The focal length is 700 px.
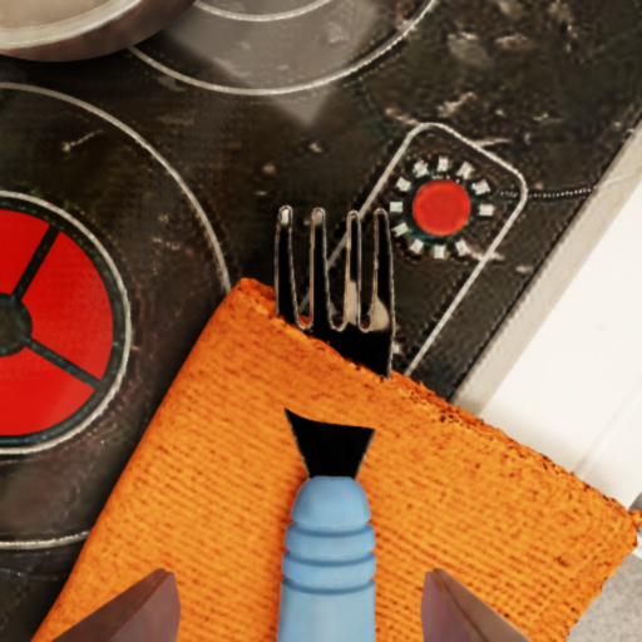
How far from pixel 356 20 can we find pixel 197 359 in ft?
0.262

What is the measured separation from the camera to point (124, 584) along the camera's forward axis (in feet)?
0.511

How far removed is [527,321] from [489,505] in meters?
0.041

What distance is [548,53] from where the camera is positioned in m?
0.149

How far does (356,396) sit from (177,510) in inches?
1.85

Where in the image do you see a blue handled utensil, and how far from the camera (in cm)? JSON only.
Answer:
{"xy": [321, 507], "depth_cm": 14.6}

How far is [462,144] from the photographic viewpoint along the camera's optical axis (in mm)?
153

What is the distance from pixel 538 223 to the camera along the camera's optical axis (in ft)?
0.506

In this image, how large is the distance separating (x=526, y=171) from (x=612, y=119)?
2.1cm

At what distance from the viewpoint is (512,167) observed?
6.02 inches

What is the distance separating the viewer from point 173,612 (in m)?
0.111

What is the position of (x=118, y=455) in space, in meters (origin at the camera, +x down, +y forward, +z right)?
(0.032, 0.166, -0.048)

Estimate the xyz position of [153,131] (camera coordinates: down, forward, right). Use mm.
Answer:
(-42, 155, -37)

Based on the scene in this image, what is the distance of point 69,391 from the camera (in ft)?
0.538

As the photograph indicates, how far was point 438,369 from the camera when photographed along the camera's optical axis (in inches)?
6.28
